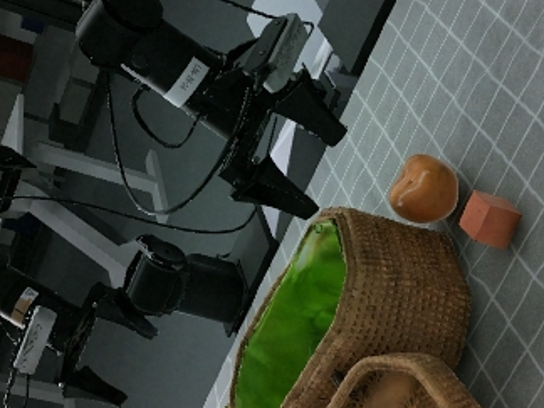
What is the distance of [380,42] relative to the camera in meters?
1.314

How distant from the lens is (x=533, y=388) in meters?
0.855

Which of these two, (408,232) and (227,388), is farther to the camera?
(227,388)

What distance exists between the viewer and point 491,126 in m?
1.018

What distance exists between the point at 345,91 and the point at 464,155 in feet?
1.403

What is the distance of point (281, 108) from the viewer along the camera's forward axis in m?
1.014

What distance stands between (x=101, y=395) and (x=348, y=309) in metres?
0.480

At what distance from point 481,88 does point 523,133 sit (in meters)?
0.098

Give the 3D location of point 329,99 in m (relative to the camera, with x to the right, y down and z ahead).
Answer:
(0.079, -0.141, 1.444)

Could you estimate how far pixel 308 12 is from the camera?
171.6 centimetres

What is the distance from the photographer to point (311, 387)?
95.2 centimetres

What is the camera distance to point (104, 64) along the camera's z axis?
93.2cm

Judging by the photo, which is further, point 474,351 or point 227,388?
point 227,388

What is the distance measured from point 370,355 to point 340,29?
61.6cm

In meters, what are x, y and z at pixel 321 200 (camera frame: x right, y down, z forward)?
(0.063, -0.004, 1.347)

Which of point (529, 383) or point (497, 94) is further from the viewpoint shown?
point (497, 94)

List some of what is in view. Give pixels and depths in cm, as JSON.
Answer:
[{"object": "brown potato", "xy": [422, 187], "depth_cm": 100.0}, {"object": "reddish-brown block", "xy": [502, 222], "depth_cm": 93.0}]

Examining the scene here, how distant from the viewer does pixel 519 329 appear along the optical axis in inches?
35.15
